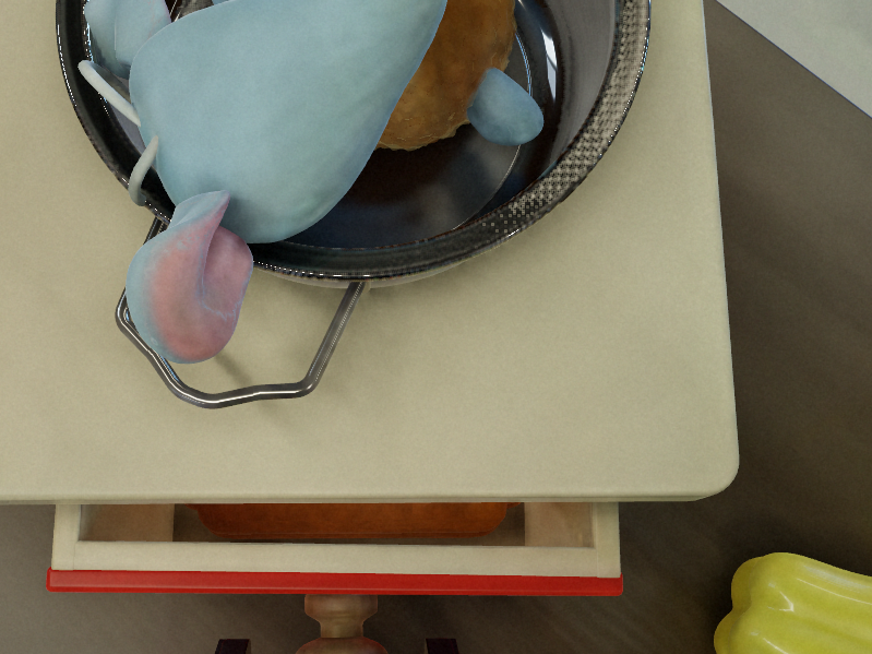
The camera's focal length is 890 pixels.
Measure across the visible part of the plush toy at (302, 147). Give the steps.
Actual span ≈ 7.1 cm
Opposite edges: (128, 184), (533, 100)
Apparent span = √((533 − 128)² + (184 − 100)²) = 414 px
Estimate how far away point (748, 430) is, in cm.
27.9
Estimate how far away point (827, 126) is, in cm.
30.0
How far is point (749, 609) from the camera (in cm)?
24.2
